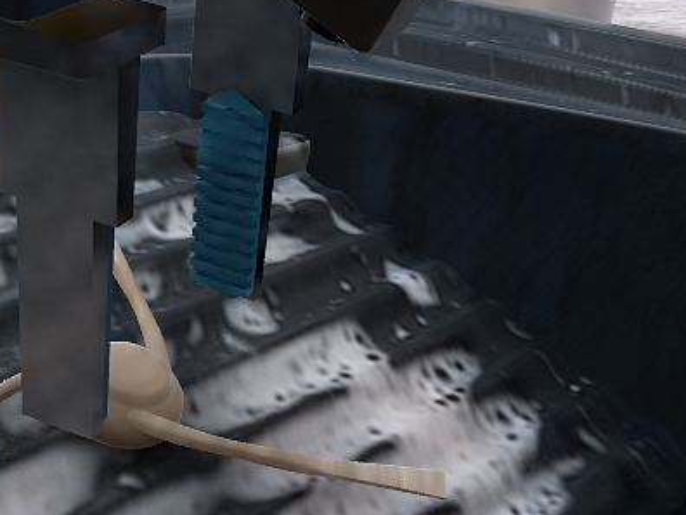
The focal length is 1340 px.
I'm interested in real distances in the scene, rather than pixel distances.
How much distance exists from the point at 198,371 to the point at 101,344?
0.239ft

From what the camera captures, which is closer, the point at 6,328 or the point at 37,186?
the point at 37,186

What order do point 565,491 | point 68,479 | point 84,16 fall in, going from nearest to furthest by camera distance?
point 84,16 → point 68,479 → point 565,491

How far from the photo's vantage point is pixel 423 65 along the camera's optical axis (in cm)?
45.4

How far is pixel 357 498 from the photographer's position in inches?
12.58

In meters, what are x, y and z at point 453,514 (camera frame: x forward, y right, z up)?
(0.326, 0.027, -0.063)

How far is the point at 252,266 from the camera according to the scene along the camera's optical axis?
324 mm

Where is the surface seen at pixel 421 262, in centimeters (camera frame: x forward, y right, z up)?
(41.8, 2.5, -0.2)

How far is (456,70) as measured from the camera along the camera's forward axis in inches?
17.64

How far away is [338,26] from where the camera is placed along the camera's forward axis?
9.56 inches

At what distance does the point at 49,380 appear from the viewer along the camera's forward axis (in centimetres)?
26.7

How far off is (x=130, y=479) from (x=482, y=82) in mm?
198

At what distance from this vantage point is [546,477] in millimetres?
354

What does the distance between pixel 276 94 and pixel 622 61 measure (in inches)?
6.63

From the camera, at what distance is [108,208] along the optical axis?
243 mm

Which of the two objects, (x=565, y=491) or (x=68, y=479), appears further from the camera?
(x=565, y=491)

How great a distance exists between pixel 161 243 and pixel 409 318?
0.075 metres
